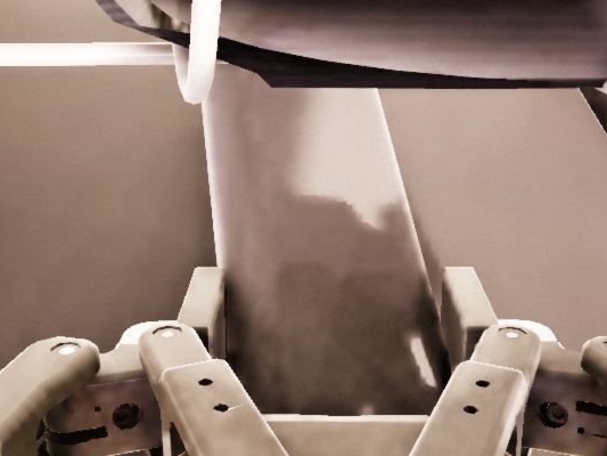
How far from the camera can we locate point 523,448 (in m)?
0.168

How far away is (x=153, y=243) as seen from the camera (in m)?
0.245

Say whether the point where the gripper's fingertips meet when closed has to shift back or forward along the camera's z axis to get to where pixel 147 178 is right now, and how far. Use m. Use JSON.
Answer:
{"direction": "forward", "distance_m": 0.045}

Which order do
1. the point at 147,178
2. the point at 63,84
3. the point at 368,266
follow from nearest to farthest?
the point at 368,266 → the point at 147,178 → the point at 63,84

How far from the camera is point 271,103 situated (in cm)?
23.4

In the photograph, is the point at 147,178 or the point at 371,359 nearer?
the point at 371,359

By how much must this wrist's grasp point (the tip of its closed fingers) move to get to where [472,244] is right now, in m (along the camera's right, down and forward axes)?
(0.044, -0.013, 0.045)

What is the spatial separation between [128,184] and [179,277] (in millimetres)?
39

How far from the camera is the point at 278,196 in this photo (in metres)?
0.214

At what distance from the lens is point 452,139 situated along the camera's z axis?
293 millimetres

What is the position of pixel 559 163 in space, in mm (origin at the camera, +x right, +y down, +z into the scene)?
(89, -22, 292)

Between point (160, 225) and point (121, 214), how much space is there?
1.2 cm

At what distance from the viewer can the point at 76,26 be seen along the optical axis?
306 mm

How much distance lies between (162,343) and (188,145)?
12.2 cm

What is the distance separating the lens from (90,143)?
268 mm

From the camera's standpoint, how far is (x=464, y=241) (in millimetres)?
261

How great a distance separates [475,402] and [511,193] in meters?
0.157

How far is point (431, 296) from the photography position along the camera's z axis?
20.7cm

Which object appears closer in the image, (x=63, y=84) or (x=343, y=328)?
(x=343, y=328)

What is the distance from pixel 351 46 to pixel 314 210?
0.126 metres

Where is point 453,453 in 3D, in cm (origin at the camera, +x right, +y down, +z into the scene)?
(2.1, 3.2, 11.9)

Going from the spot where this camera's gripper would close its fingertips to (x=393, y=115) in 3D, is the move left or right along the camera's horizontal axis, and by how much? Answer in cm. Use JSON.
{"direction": "right", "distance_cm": 2.4}

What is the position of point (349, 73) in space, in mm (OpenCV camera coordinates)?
(5, -17, 93)

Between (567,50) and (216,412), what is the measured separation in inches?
2.90

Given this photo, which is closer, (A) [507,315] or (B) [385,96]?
(A) [507,315]

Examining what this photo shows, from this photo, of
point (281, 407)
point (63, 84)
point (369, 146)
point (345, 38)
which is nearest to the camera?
point (345, 38)

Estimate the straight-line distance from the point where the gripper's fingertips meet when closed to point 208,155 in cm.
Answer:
5.6
